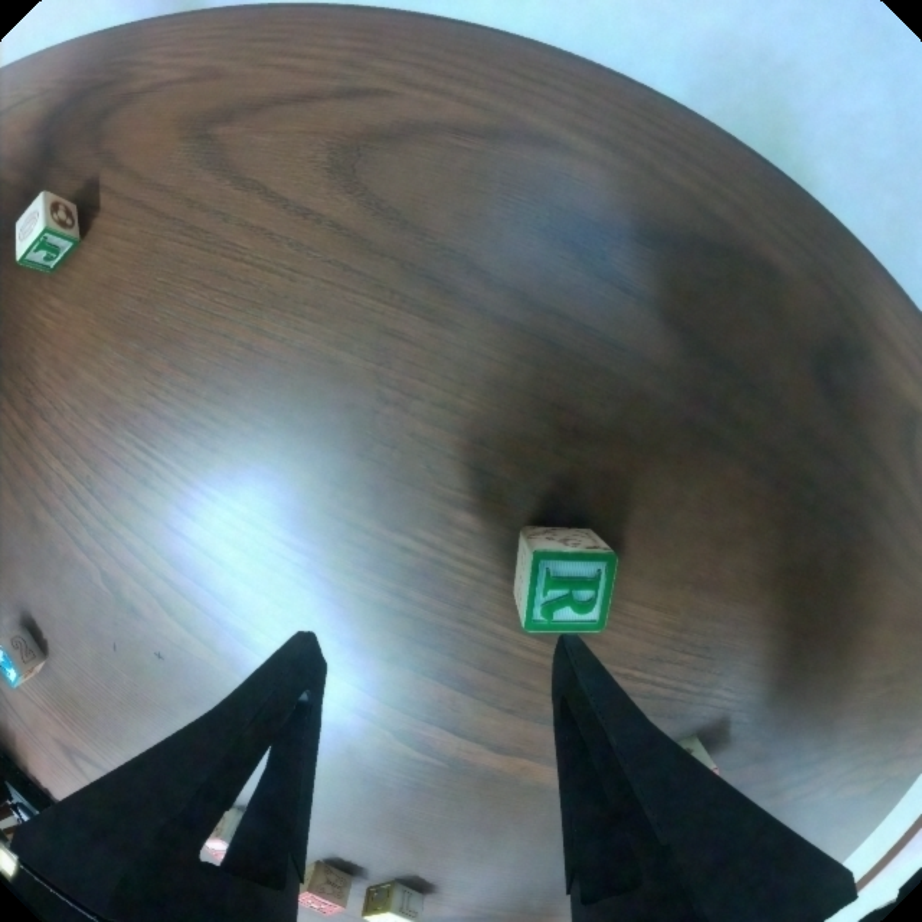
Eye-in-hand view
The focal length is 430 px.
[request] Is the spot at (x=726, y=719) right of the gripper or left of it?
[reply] right
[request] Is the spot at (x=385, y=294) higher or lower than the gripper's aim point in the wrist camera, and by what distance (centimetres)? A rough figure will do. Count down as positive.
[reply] -7
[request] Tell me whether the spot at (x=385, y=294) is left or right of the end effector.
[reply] left
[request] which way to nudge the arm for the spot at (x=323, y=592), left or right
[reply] left
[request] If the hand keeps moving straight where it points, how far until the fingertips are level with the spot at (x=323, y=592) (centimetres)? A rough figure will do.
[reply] 6
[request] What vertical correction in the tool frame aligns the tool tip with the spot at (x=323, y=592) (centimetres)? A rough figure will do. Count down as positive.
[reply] +4
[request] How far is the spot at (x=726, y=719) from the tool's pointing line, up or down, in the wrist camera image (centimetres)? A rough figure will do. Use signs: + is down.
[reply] +12
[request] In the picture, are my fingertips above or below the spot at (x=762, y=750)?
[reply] above
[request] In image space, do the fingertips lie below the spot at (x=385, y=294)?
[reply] yes
